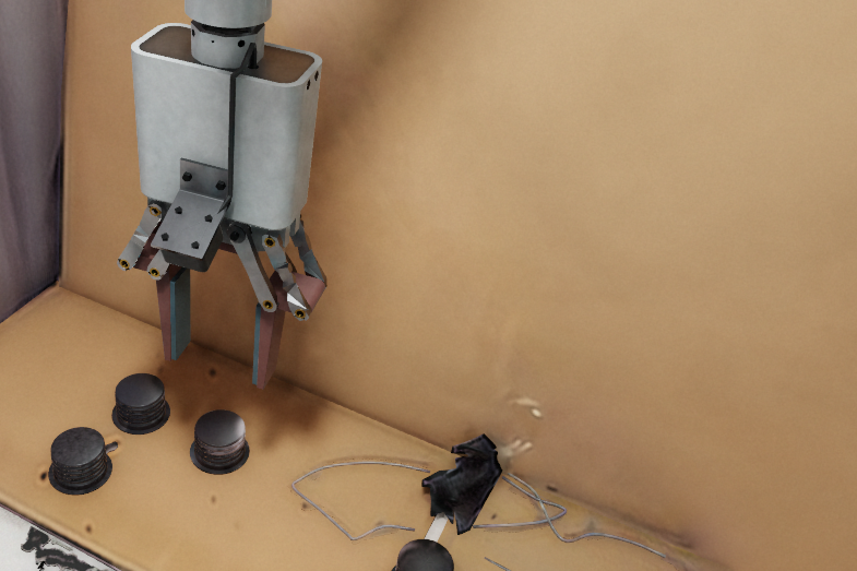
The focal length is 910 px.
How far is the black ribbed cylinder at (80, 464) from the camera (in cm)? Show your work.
Actual span ≈ 4.0 cm
Edge pixels: (80, 426), (80, 494)
Apparent span = 494 − 426 = 68 px
Depth = focal length × actual span / apparent span = 910 × 4.0 / 68 = 53.5 cm
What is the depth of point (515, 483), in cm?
59.0
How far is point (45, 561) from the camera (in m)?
0.516
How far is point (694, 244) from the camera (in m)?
0.497
